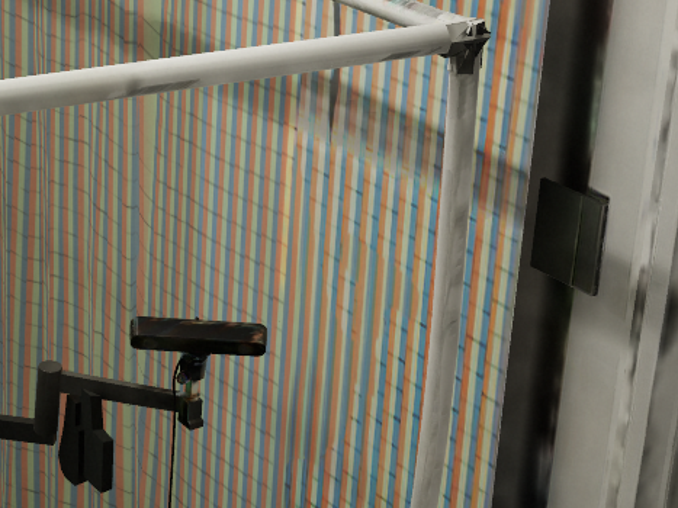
Guess how far the surface at (620,63) is from the lens. Give it in feet.
approx. 7.5 feet
Depth of the surface at (520,469) from the viewer? Give it in feet.
approx. 8.4 feet
From the camera, how far is the surface at (513,491)? Give it in feet.
approx. 8.5 feet
Find the distance between the surface at (668,179) and the camera. Give it in feet.
approx. 7.3 feet
Who is nearer to the camera, the surface at (655,2) or the surface at (221,163)?
the surface at (655,2)
what is distance of the surface at (37,235) to the camera
Give it in feet.
approx. 11.5 feet
How far does the surface at (655,2) sit from the surface at (520,469)? Give it in feet.
approx. 2.3 feet
